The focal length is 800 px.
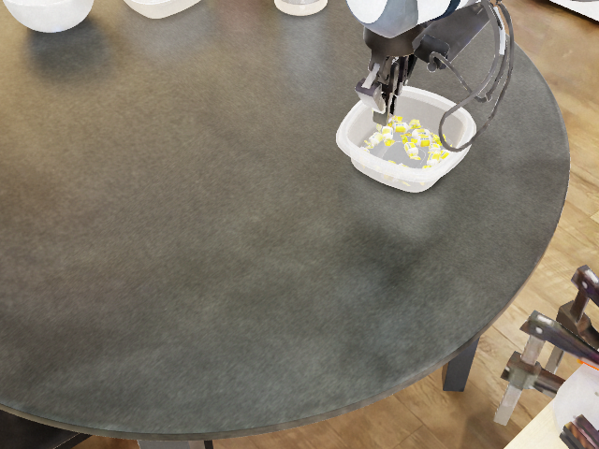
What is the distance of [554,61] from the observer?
99.90 inches

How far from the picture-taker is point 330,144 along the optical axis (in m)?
1.189

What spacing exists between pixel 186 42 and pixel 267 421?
731 mm

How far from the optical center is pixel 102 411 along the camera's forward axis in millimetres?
898

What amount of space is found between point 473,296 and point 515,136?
1.031ft

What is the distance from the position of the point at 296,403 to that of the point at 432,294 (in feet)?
0.747

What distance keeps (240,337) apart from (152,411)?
0.135 meters

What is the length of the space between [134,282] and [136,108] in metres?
0.345

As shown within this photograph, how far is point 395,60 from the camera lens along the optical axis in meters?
1.020

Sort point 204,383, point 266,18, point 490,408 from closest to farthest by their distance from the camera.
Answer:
1. point 204,383
2. point 266,18
3. point 490,408

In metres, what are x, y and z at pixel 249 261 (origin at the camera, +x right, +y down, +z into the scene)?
(-0.065, 0.048, 1.040)

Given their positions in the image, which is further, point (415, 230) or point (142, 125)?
point (142, 125)

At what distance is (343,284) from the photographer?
101.2cm

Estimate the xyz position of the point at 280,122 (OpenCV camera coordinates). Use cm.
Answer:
(-2.9, -15.6, 122.4)

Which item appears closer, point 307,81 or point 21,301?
point 21,301

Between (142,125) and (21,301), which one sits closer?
(21,301)

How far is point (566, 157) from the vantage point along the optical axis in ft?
3.811

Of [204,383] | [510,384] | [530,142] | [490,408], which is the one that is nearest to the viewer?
[204,383]

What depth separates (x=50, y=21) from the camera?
133.4cm

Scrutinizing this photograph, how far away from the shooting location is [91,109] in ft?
4.105

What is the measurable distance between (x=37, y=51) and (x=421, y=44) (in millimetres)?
734

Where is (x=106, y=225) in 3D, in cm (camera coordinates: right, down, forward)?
(-26.2, 0.2, 108.6)

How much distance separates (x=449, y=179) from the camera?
113.6cm
